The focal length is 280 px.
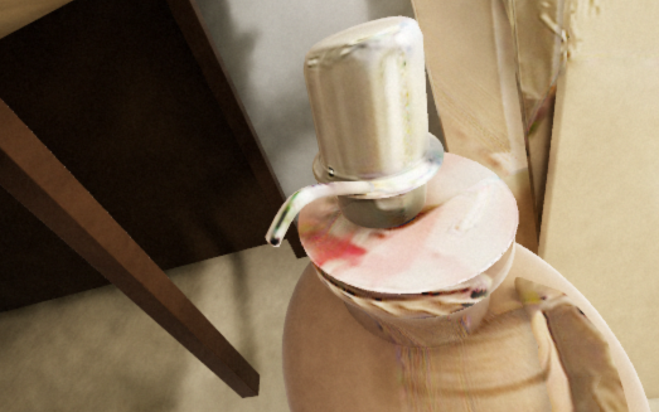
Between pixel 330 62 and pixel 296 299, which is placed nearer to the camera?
pixel 330 62

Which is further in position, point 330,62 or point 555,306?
point 555,306

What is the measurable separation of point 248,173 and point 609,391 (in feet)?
2.125

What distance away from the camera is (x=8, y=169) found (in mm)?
219

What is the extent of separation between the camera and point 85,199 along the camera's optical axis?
0.937 ft

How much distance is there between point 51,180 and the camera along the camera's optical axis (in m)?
0.248

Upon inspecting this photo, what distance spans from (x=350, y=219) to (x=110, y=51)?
611 mm

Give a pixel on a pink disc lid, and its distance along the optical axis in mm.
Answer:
(432, 247), 187 mm

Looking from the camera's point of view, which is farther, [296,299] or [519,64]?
[519,64]

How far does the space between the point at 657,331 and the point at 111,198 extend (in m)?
1.072

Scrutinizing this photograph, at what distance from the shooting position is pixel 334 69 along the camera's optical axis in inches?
5.51

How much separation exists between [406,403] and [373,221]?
0.129 m

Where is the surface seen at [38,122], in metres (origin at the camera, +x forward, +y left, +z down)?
(0.514, 0.687, -0.195)

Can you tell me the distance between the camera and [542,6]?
12.98 inches

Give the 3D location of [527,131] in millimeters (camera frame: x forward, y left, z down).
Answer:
(388, -229, -98)

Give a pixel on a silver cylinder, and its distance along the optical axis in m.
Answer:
(373,116), 0.150 m

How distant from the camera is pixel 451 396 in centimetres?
22.0

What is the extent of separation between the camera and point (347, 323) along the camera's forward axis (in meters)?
0.258

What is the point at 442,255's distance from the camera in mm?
182
